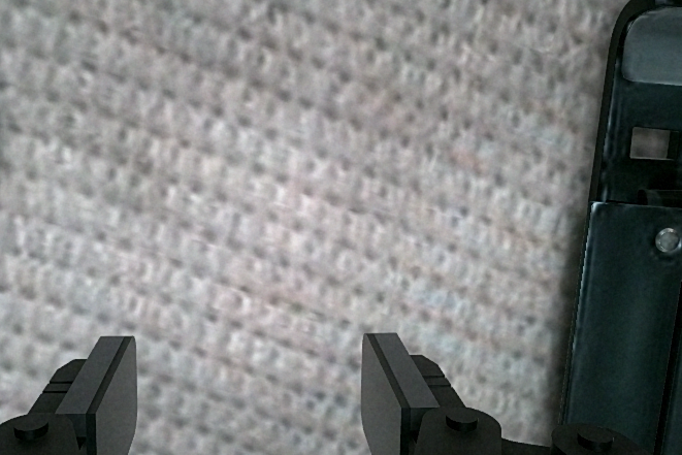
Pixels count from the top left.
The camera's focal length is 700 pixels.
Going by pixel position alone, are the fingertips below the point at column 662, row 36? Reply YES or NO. YES
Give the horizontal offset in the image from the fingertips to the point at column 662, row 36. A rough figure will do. Right by 12 centimetres
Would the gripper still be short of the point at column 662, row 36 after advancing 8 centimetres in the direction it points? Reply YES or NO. NO
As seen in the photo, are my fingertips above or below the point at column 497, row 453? Above
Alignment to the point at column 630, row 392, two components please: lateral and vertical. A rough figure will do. Right by 11 centimetres, then down by 3 centimetres
